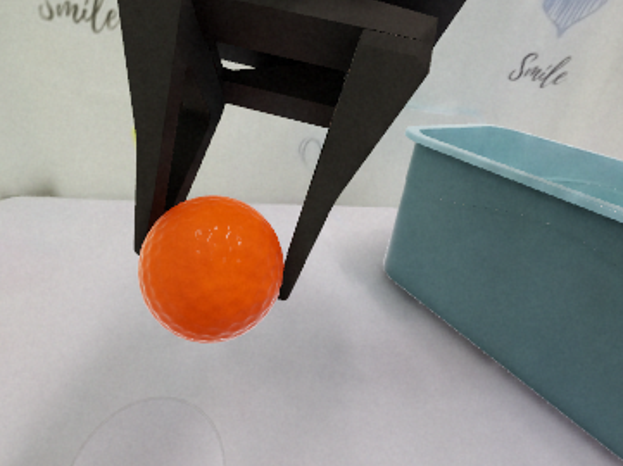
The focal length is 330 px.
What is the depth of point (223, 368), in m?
0.280
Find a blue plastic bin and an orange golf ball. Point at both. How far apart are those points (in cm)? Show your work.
Blue plastic bin: at (573, 254), depth ≈ 25.7 cm
Orange golf ball: at (207, 266), depth ≈ 8.1 cm
Offset across the image ≈ 25.3 cm
Depth offset = 25.7 - 8.1 = 17.6 cm
Total distance = √(offset across the image² + depth offset²) = √(25.3² + 17.6²) = 30.8 cm
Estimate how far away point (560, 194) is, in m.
0.247
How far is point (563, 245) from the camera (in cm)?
26.2
